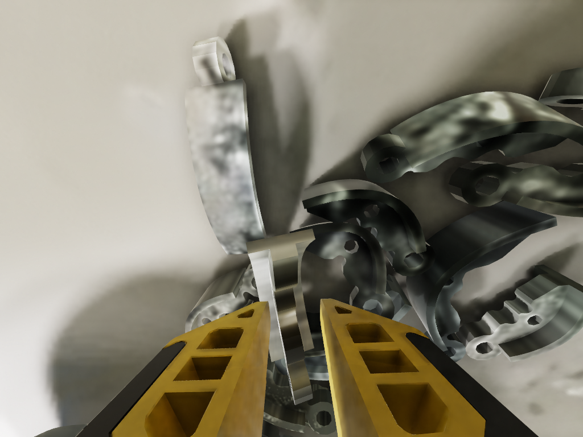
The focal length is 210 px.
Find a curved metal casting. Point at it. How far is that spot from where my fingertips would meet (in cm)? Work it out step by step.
Where the fingertips would meet: pixel (295, 309), depth ≈ 9.2 cm
Curved metal casting: pixel (546, 306), depth ≈ 9.2 cm
Ahead = object depth − fingertip depth = 9.2 − 9.2 = 0.0 cm
Right of the fingertips ≈ 10.9 cm
Down from the fingertips ≈ -0.2 cm
Distance = √(ahead² + right² + down²) = √(0.0² + 10.9² + (-0.2)²) = 10.9 cm
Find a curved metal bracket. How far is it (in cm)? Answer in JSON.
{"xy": [276, 280], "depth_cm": 6.9}
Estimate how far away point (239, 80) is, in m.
0.073
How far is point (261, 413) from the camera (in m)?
0.070
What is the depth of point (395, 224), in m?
0.085
